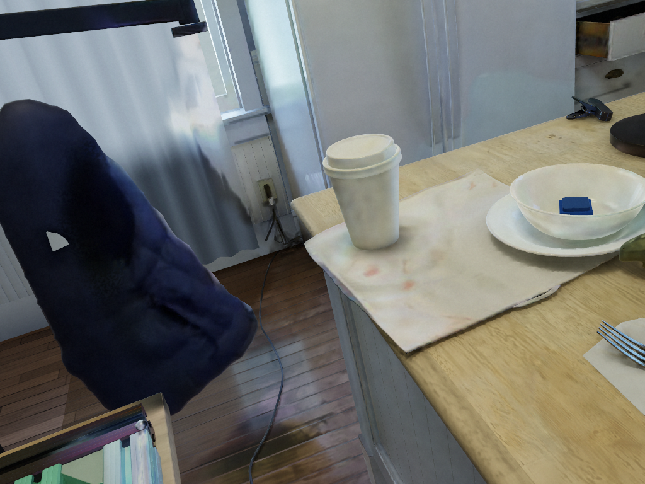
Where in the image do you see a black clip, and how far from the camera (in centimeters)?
[591, 105], 88.7 centimeters

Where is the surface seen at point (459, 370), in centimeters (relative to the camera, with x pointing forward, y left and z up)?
(45.4, -11.4, -10.7)

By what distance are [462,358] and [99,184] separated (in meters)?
0.41

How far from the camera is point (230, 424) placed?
1.70m

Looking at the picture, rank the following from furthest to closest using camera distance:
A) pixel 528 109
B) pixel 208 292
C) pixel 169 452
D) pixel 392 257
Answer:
pixel 528 109, pixel 208 292, pixel 392 257, pixel 169 452

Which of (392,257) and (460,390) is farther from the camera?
(392,257)

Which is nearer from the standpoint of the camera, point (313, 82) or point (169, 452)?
point (169, 452)

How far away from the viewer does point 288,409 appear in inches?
67.32

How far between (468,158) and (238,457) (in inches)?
45.46

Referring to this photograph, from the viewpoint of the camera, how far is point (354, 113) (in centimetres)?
168.8

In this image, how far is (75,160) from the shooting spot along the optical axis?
56.5cm

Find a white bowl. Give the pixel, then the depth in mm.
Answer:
(616,186), 612 mm

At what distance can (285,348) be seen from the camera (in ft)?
6.48

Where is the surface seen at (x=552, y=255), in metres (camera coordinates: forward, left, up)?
(0.536, -0.226, -0.013)

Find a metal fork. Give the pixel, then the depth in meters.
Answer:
(638, 362), 0.415 meters

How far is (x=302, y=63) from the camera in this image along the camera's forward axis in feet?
5.28

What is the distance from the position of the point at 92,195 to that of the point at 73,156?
0.143 ft

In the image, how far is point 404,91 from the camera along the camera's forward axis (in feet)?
5.60

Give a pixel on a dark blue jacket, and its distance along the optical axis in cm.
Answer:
(167, 333), 65.8 cm

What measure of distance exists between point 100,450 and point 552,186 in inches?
21.78

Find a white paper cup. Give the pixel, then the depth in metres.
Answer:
[363,198], 0.605 metres

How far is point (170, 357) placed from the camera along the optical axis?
26.54 inches
